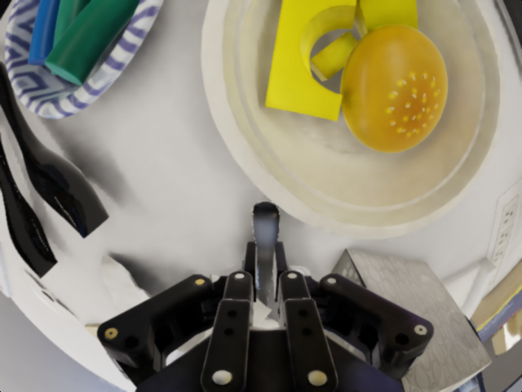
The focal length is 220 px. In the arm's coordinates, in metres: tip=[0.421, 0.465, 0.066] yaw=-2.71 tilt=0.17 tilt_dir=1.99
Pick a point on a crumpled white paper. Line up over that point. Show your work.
Crumpled white paper: at (127, 295)
Spot straight below the gripper: (264, 237)
Gap right in the image ≈ -0.135 m
Gap up in the image ≈ -0.069 m
Image right, in the arm's axes = (cos(yaw), sin(yaw)) = (cos(-2.71), sin(-2.71)) = (-0.908, -0.418)
Image up, in the arm's axes = (-sin(yaw), cos(yaw)) = (0.418, -0.908)
Move = gap right × image right + gap up × image up = -0.135 × (-0.908, -0.418) + (-0.069) × (0.418, -0.908) = (0.094, 0.119) m
Goal = tip + move = (0.421, 0.465) + (0.094, 0.119) = (0.515, 0.584) m
Distance to move = √(0.094² + 0.119²) = 0.152 m
Lined up already (within 0.02 m)? 0.152 ≥ 0.02, so no
